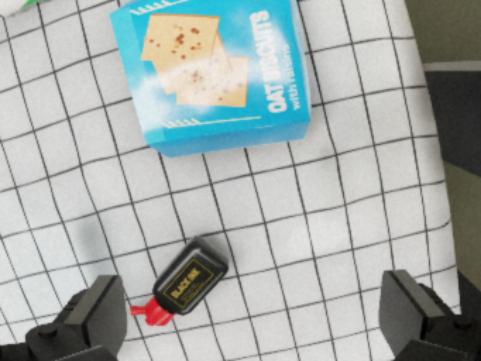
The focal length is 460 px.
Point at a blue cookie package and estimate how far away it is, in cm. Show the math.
Location: (248, 55)
Edge pixels: (128, 82), (303, 43)
Apparent size = sqrt((303 - 128)**2 + (82 - 43)**2) = 179 px
Actual size ~ 14.2 cm
Distance = focal length * actual size / apparent size = 460 * 14.2 / 179 = 36.5 cm
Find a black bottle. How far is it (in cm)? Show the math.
Location: (171, 294)
Edge pixels: (161, 307), (216, 248)
Apparent size = sqrt((216 - 161)**2 + (307 - 248)**2) = 81 px
Actual size ~ 7.6 cm
Distance = focal length * actual size / apparent size = 460 * 7.6 / 81 = 43.2 cm
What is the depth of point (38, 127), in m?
0.402
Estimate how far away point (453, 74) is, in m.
0.557
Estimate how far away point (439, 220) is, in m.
0.435
